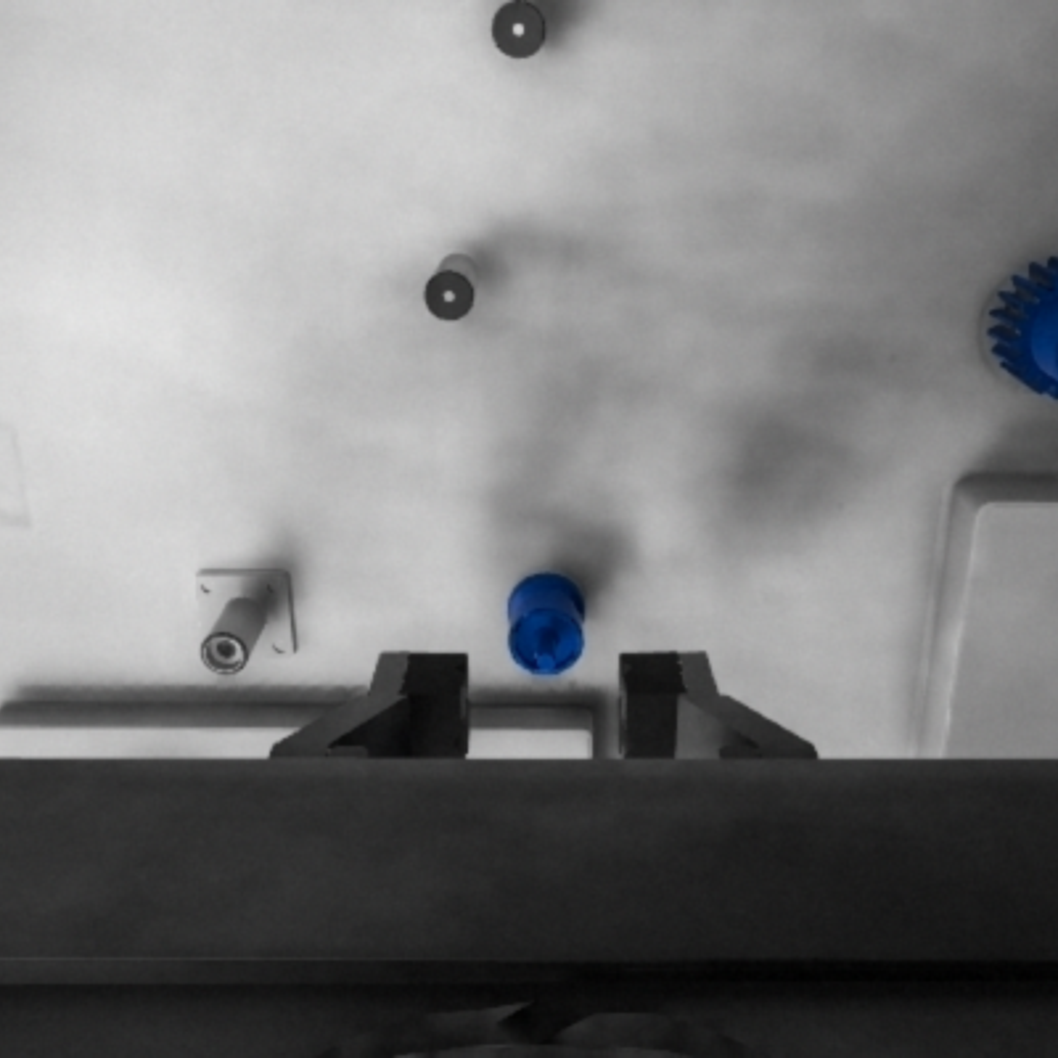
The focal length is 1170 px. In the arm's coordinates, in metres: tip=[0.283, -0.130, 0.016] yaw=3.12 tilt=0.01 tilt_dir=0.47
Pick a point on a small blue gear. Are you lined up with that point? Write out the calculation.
Small blue gear: at (1038, 334)
Going straight down, the gripper lands at: (544, 659)
Gap right in the image ≈ 0.080 m
Gap up in the image ≈ 0.060 m
Image right, in the arm's axes = (cos(yaw), sin(yaw)) = (cos(3.12), sin(3.12)) = (-1.000, 0.022)
Image up, in the arm's axes = (-sin(yaw), cos(yaw)) = (-0.022, -1.000)
Move = gap right * image right + gap up * image up = 0.080 * (-1.000, 0.022) + 0.060 * (-0.022, -1.000) = (-0.081, -0.058) m
Goal = tip + move = (0.283, -0.130) + (-0.081, -0.058) = (0.202, -0.188) m
Length of the move = sqrt((-0.081)^2 + (-0.058)^2) = 0.100 m
Lined up (within 0.02 m)? 0.100 >= 0.02, so no
